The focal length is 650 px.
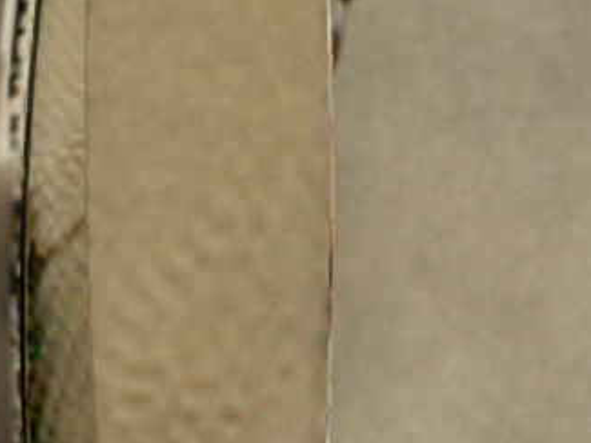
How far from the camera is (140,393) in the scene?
0.240ft

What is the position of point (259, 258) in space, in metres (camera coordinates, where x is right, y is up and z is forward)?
(-0.004, -0.004, 0.073)

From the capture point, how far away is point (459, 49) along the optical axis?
13.21 inches

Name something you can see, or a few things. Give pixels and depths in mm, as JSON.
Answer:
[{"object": "long board", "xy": [235, 393], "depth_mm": 74}]

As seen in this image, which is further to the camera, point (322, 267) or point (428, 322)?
point (428, 322)

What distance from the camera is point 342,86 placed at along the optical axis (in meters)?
0.34

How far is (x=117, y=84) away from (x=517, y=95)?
300 mm

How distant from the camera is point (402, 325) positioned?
1.066ft

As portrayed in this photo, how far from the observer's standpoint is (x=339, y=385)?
0.32 metres

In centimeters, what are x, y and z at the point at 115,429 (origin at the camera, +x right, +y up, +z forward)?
(-2.2, -2.5, 7.3)

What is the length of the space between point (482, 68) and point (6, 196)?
264 millimetres

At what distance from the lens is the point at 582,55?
0.33 metres

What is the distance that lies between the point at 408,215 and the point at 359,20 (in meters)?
0.11

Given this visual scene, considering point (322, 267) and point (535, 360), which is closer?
point (322, 267)

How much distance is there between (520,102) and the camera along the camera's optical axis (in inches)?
13.06

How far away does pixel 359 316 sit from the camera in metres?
0.33

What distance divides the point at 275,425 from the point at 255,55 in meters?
0.04
